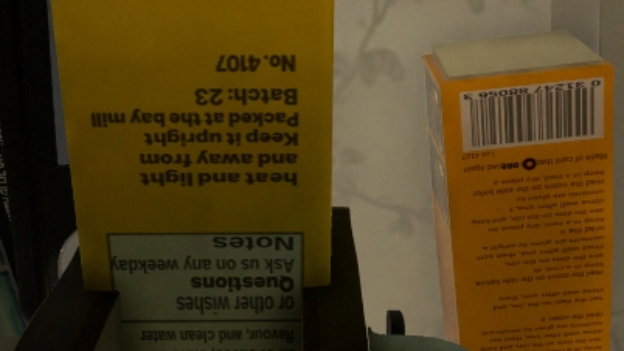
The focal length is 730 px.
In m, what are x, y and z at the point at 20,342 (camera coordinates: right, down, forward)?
(-0.027, 0.015, 0.068)

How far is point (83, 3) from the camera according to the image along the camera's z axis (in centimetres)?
6.6

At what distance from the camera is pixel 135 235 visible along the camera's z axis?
0.07 m

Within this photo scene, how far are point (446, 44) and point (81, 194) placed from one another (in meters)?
0.19

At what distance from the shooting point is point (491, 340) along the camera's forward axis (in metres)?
0.24

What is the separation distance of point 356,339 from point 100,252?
0.03 metres

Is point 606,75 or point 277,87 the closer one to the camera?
point 277,87

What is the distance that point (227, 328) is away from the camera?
0.08 metres

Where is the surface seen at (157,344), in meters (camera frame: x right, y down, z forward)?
(-0.017, 0.018, 0.079)

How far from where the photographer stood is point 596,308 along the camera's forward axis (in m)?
0.23

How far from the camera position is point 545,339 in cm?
23.8

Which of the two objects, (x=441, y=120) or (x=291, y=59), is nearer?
(x=291, y=59)

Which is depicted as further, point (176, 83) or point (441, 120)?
point (441, 120)

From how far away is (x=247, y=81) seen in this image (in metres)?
0.07

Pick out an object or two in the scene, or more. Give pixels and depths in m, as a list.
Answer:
- orange box [514, 224]: 0.224 m
- slim yellow green box [182, 154]: 0.072 m

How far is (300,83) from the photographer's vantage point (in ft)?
0.23

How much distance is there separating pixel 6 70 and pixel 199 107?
6.18 inches
